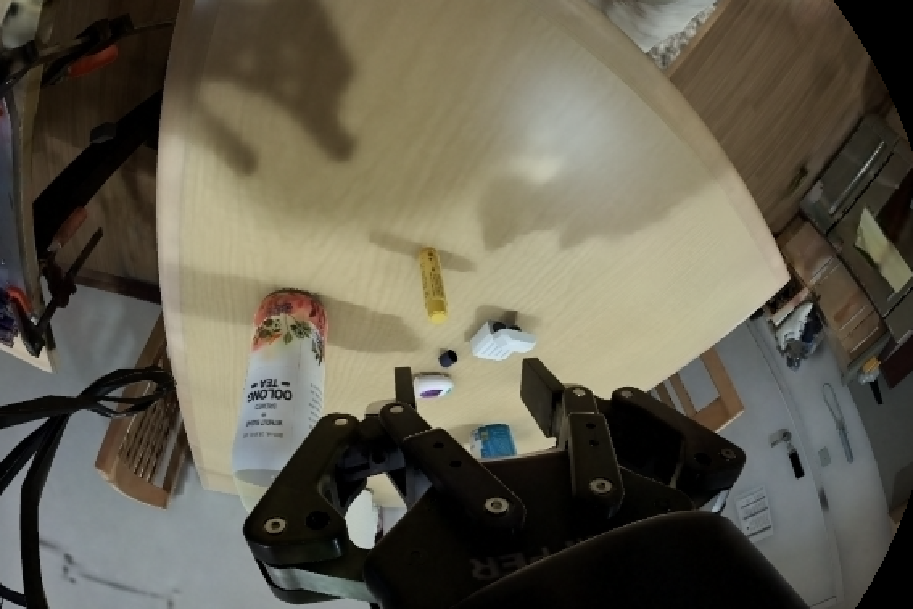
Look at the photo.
Input: wrist view, how much up or down to line the jaws with the yellow lip balm at (435, 306)? Report lengths in centimeters.
Output: Up: 1.6 centimetres
Input: In the left-right direction, how far is the yellow lip balm at (435, 306) from the fingers? Report lengths in centimeters.
Output: Left: 0.6 centimetres
Input: Do we move right or left to line up with the white earbud case at (491, 345)?
Output: Right
Input: Pixel (632, 87) is the target. How far do I shift sideways and vertically to align? Report lengths in centimeters.
Output: Right: 12.1 centimetres; up: 17.2 centimetres
Input: Is the gripper going to be short of the white earbud case at (491, 345) even after moving 29 centimetres in the direction it points?
Output: No
Input: If the end effector travels 5.2 centimetres straight along where it's pointed, does it stop short of the yellow lip balm at (435, 306)?
Output: Yes
